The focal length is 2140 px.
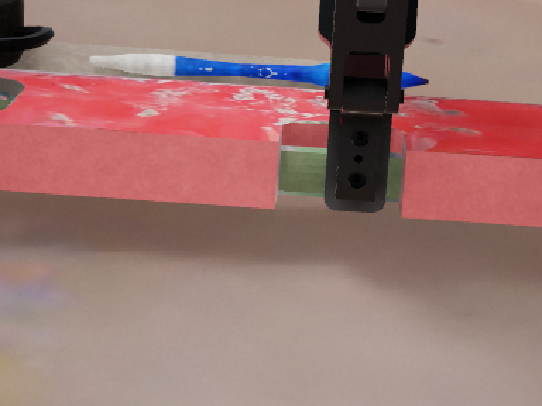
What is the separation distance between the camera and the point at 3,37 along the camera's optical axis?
3.053 ft

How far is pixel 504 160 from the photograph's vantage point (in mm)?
763

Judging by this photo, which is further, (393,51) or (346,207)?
(346,207)

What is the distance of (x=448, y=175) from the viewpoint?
766 millimetres

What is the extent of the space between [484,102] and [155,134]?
13.4cm

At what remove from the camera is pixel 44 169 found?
77.1cm

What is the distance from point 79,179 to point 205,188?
45 mm

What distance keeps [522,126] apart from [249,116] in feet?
0.334

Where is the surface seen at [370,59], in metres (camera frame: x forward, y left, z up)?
(0.813, -0.038, 0.054)

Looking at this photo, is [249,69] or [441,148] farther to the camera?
[249,69]

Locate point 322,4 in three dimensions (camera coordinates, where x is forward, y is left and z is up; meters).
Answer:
(0.743, -0.018, 0.069)

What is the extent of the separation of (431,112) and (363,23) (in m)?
0.101

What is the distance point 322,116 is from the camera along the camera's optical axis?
2.594ft

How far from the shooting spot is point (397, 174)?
0.770m

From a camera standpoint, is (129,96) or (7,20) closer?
(129,96)

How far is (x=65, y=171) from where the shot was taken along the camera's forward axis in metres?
0.771

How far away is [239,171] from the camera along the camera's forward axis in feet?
2.521
